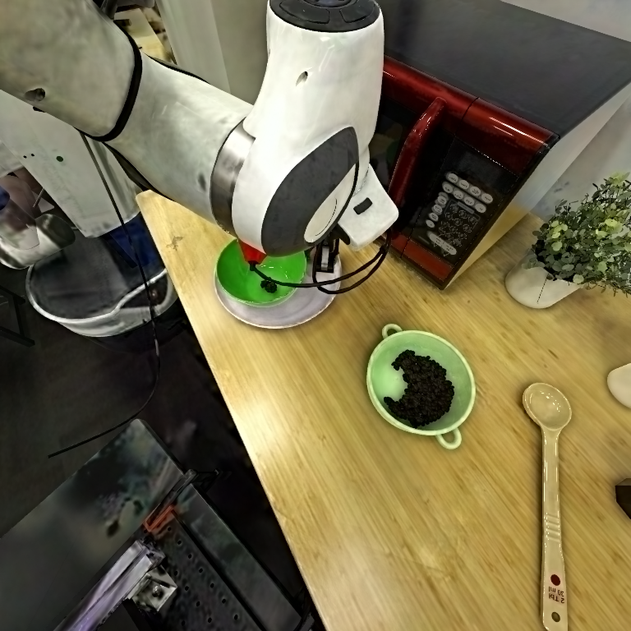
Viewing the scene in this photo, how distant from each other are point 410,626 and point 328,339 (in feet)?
1.24

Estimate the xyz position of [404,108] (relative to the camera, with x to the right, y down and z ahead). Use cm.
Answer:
(12.0, -27.8, 38.4)

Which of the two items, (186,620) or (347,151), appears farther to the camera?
(186,620)

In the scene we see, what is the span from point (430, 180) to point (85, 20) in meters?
0.40

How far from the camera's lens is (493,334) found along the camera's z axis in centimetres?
50.8

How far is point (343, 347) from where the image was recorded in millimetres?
500

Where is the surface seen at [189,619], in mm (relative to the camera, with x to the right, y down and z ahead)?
(-171, 413, 387)

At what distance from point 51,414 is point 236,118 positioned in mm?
1632

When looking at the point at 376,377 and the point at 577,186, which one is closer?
the point at 376,377

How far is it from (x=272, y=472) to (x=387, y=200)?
0.39 meters

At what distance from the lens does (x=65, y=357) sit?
4.501 ft

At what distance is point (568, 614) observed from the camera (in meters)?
0.34

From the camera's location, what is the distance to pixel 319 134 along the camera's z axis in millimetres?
189

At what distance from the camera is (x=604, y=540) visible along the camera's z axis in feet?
1.22

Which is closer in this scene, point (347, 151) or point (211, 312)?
point (347, 151)

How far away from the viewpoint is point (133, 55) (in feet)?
0.56

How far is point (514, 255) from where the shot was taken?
1.936ft
